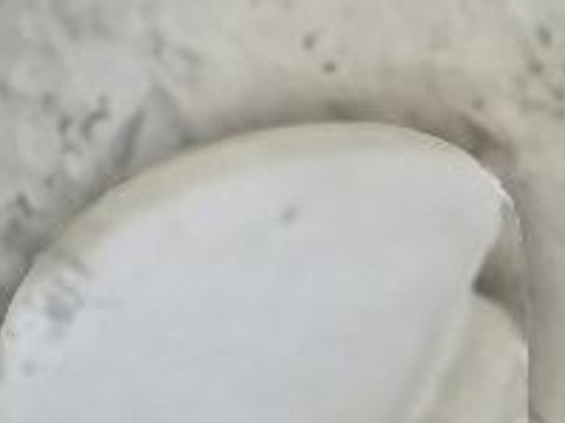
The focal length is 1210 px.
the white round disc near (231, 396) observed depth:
11 in
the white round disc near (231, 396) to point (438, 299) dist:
2 in
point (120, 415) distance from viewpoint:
11 in
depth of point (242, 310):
11 in
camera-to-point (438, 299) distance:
11 in
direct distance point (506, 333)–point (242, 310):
2 in
